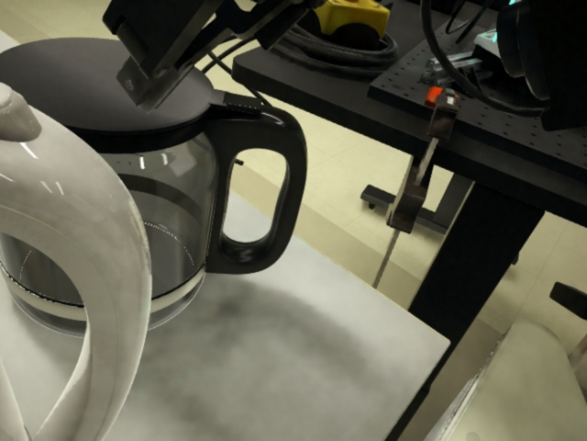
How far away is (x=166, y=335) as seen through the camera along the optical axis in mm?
337

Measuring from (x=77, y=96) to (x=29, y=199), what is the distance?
6.73 inches

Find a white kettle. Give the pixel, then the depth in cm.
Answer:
(40, 186), 10.0 cm

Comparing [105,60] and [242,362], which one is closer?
[105,60]

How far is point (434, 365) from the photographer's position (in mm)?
368

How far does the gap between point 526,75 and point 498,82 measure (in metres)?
0.521

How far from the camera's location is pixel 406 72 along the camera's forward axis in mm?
537

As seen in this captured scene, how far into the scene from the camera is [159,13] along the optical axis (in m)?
0.148

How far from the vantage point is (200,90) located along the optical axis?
0.288 meters

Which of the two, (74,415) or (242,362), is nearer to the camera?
(74,415)

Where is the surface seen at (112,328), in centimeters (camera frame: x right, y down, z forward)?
(-5.0, 3.0, 13.2)

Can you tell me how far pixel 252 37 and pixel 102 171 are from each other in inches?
20.54

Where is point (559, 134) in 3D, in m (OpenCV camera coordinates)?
(0.269, -0.087, 0.484)

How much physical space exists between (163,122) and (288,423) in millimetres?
198

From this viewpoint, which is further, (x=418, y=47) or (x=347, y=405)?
(x=418, y=47)

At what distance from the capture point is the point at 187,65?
0.181 metres

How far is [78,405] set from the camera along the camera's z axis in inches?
6.21

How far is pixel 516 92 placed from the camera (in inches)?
22.33
